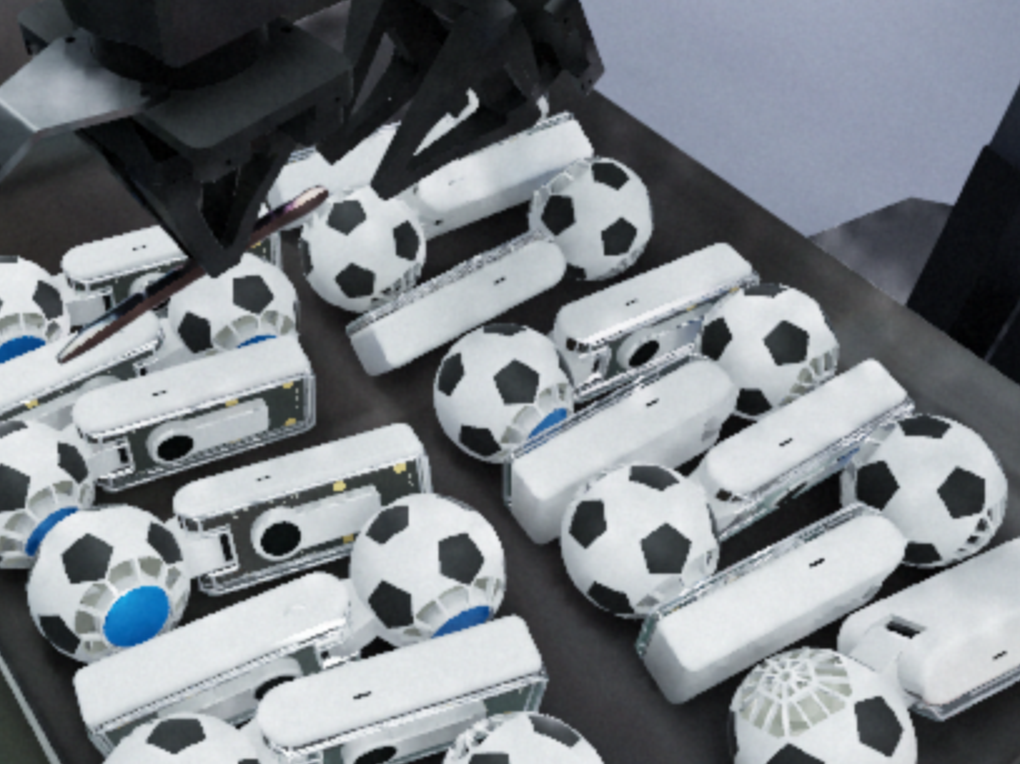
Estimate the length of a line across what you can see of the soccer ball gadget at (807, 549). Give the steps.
Real size ≈ 16.4 cm
Endpoints: (639, 635), (994, 454)
Apparent size = sqrt((994 - 639)^2 + (635 - 454)^2) = 398 px
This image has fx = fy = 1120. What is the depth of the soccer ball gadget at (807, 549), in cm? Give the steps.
Depth = focal length * real size / apparent size = 1120 * 16.4 / 398 = 46.2 cm
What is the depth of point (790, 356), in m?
0.498
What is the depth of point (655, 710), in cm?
45.3
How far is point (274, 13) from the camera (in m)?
0.340
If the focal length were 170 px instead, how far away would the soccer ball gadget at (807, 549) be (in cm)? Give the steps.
Depth = focal length * real size / apparent size = 170 * 16.4 / 398 = 7.0 cm
